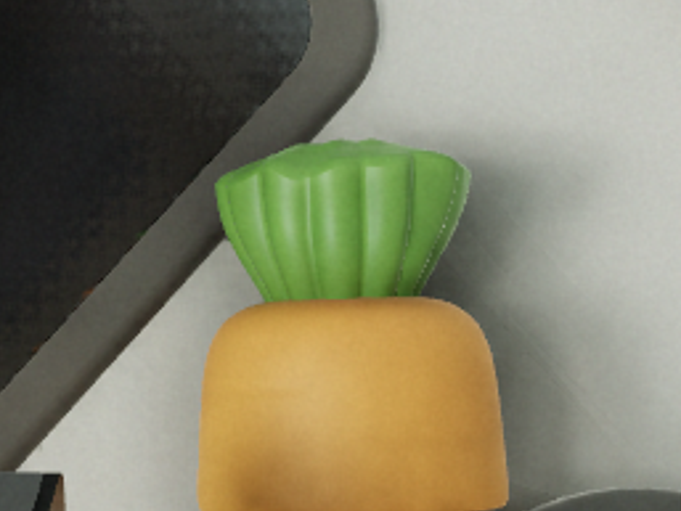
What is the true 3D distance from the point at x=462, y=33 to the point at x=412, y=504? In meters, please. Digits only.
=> 0.076
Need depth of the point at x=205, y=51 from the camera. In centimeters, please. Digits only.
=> 26.9
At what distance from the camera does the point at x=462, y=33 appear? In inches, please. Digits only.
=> 11.1
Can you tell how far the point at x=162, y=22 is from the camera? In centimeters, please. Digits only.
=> 26.8
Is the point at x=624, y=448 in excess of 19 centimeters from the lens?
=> Yes
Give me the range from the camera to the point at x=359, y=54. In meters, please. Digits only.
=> 0.275
